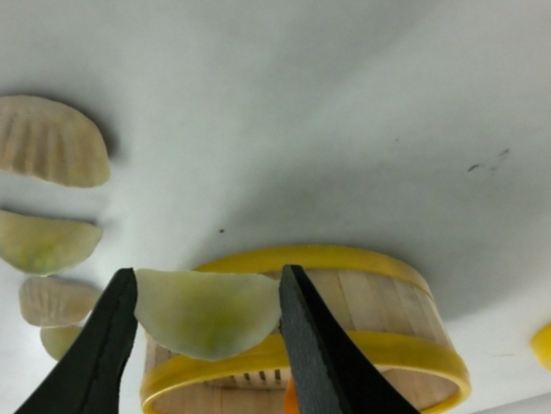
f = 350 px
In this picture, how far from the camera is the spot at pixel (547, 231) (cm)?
Along the camera's viewing axis, the spot at pixel (547, 231) is 23.7 centimetres out.
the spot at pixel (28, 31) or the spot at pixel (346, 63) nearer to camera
Comparing the spot at pixel (28, 31) with the spot at pixel (346, 63), the nearer to the camera is the spot at pixel (28, 31).
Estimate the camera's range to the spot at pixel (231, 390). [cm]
In this image, the depth of the spot at pixel (231, 390) is roughly 34.6 centimetres.
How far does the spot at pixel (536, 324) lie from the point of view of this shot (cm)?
Measured from the camera, the spot at pixel (536, 324) is 35.8 centimetres away.
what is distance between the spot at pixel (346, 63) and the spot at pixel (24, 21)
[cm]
The vector from the spot at pixel (346, 63) to the spot at pixel (24, 21) has a length of 10.7 centimetres.
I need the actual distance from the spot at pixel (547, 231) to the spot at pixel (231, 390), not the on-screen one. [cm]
Measured in 3D, the distance from the spot at pixel (547, 231) to the spot at pixel (231, 390) is 27.8 centimetres.
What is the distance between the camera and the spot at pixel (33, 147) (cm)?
The photo places the spot at pixel (33, 147) at a depth of 10.6 centimetres.
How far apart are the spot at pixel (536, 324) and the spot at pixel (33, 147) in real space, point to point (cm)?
distance from the spot at pixel (536, 324) to the spot at pixel (33, 147) is roughly 40.5 centimetres
